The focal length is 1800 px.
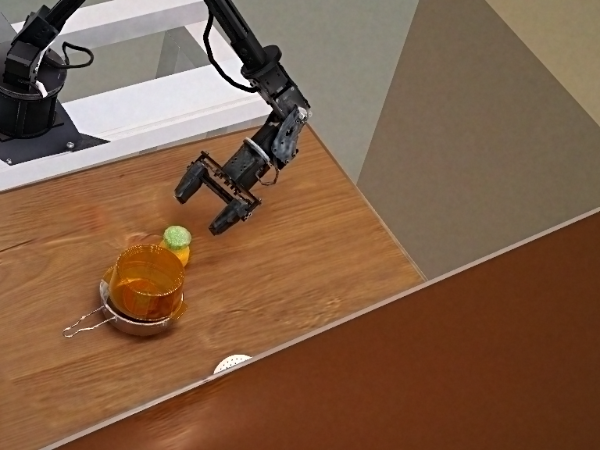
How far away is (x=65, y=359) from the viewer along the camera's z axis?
6.557 ft

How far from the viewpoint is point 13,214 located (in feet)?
6.991

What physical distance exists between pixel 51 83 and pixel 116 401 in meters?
0.418

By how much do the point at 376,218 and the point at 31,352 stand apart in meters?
0.496

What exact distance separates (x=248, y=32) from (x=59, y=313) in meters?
0.386

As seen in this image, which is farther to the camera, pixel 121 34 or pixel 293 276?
pixel 121 34

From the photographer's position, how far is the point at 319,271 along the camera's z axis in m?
2.176

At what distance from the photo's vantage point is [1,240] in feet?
6.887

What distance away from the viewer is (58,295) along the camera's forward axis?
206.0 cm

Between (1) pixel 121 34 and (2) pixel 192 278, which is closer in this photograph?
(2) pixel 192 278

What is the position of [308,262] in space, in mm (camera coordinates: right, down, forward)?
(11, 46, 2181)

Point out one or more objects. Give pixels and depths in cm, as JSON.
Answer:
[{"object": "silver pot", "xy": [134, 324], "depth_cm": 202.5}, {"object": "amber bowl", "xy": [158, 290], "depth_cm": 200.4}]

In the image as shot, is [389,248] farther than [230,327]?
Yes

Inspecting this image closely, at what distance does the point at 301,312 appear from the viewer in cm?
212.3

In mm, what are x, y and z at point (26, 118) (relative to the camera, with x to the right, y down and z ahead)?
(-330, -129, 2175)

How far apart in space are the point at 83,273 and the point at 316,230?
304 mm

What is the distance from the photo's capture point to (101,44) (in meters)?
2.412

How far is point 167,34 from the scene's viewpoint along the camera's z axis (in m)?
2.529
